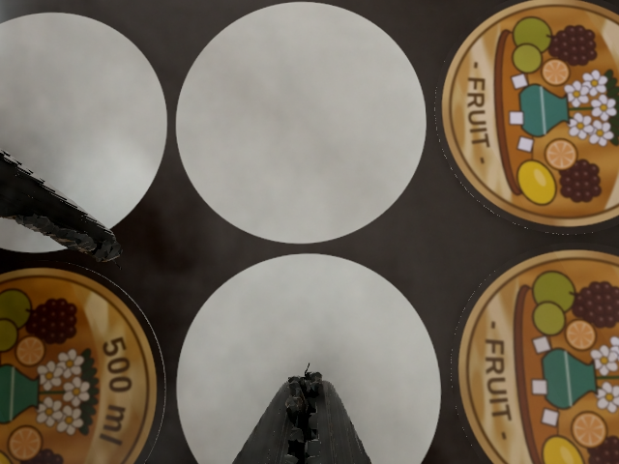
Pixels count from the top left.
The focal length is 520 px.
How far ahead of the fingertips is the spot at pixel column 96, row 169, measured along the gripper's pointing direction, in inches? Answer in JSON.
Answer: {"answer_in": 2}
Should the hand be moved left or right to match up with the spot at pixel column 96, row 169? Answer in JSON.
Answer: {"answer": "left"}
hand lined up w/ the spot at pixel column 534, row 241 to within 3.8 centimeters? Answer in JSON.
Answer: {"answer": false}
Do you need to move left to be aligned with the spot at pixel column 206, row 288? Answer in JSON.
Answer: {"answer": true}
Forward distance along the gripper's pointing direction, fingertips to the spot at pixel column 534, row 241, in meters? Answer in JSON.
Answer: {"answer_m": 0.04}
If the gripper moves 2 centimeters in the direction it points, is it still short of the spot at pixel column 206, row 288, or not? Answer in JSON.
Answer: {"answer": true}
